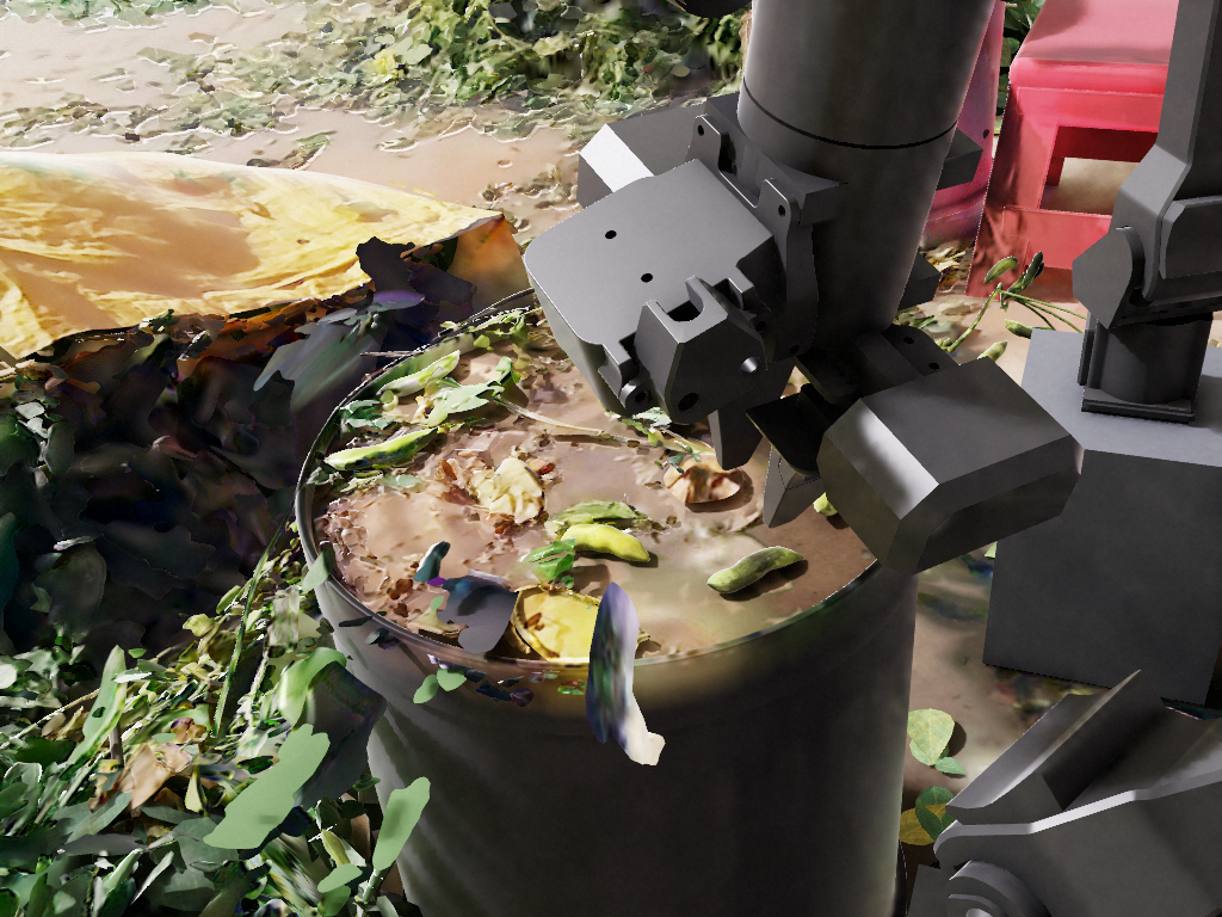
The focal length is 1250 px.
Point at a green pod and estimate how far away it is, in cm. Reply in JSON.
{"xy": [763, 558], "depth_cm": 46.4}
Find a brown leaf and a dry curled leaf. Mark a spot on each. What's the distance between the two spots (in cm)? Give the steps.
Brown leaf: at (698, 490), depth ≈ 50.5 cm
Dry curled leaf: at (525, 488), depth ≈ 51.8 cm
Gap across the image ≈ 7.1 cm
Depth gap = 51.8 - 50.5 = 1.3 cm
Total distance = √(gap across the image² + depth gap²) = √(7.1² + 1.3²) = 7.2 cm
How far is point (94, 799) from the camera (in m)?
0.544
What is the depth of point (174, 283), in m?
0.853
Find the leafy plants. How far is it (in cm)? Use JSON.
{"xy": [111, 789], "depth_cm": 54.8}
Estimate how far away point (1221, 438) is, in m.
0.735
